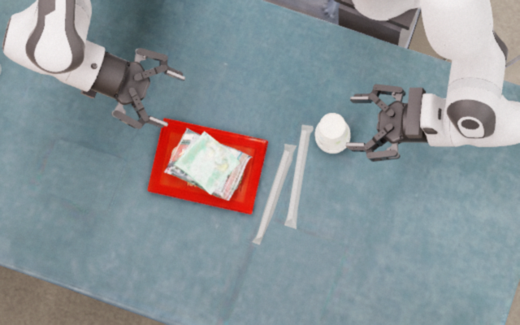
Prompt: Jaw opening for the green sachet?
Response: Just about 0.10 m.

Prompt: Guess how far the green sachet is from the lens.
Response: Somewhere near 2.46 m.

